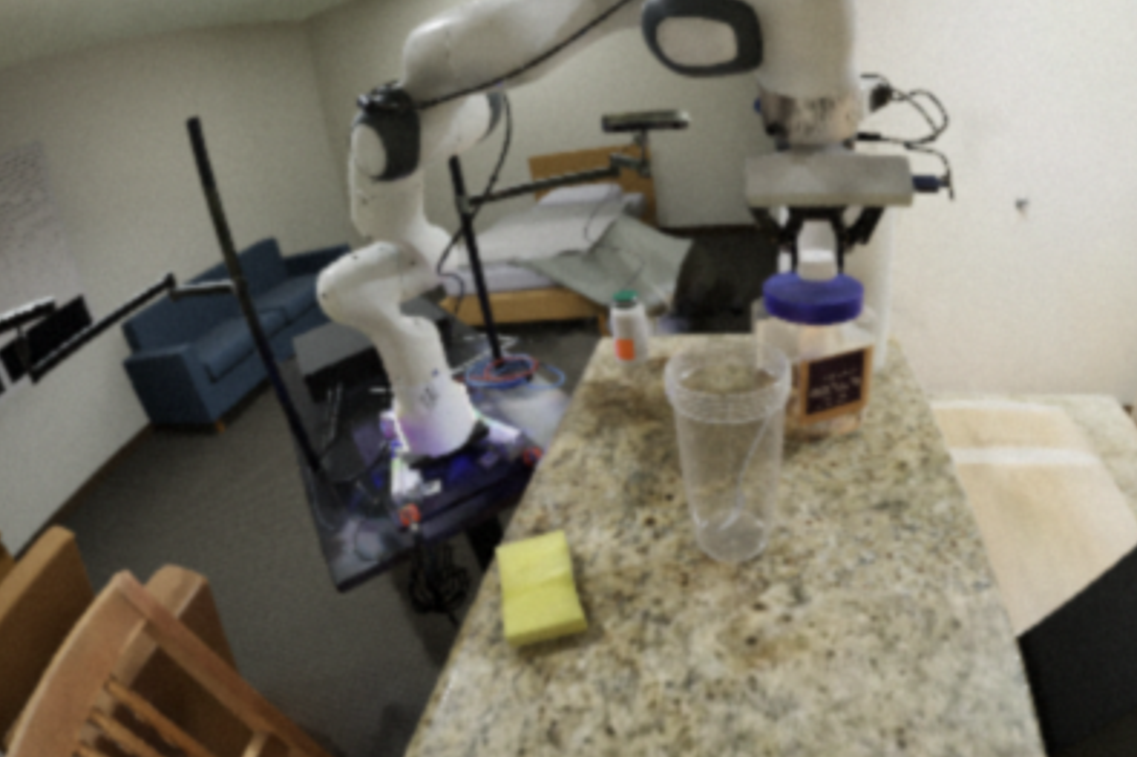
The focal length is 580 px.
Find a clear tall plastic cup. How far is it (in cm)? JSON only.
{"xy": [723, 476], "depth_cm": 45.8}
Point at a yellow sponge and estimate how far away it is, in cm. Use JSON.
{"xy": [528, 565], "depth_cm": 53.0}
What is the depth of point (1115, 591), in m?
0.354
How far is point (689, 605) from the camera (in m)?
0.491
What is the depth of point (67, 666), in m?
0.368
